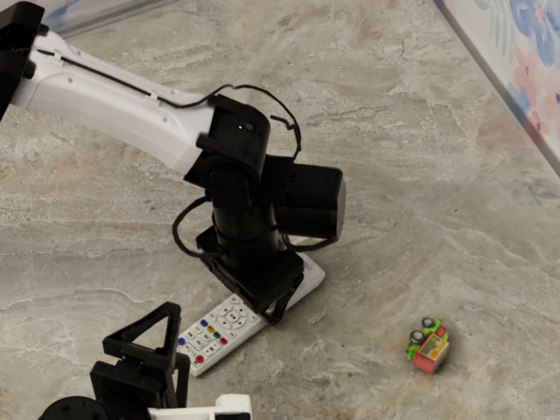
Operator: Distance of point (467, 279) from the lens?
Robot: 1.72 m.
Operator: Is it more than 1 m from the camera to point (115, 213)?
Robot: Yes.
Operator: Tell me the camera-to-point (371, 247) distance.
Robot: 1.76 m.
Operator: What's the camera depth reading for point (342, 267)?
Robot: 1.74 m.
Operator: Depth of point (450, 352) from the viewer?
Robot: 1.67 m.
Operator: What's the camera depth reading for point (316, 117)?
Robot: 1.88 m.
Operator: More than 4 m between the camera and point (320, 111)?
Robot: No.
